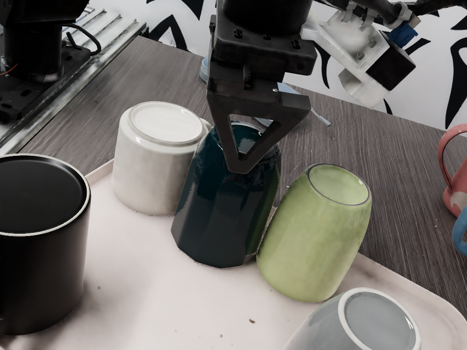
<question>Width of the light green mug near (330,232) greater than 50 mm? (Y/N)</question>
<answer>Y</answer>
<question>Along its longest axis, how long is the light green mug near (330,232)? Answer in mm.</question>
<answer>123 mm</answer>
